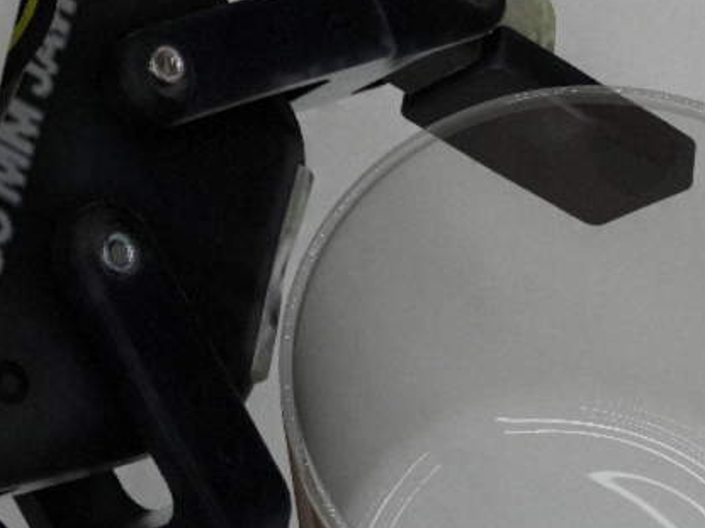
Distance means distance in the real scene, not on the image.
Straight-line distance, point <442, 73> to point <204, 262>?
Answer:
0.061 metres
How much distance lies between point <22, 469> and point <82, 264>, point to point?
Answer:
0.024 metres
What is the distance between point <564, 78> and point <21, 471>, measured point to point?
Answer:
0.107 metres
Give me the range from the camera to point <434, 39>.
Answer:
0.436 metres
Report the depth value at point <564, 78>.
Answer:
0.453 metres
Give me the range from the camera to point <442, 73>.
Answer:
0.453 metres
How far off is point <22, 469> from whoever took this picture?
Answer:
0.384 metres
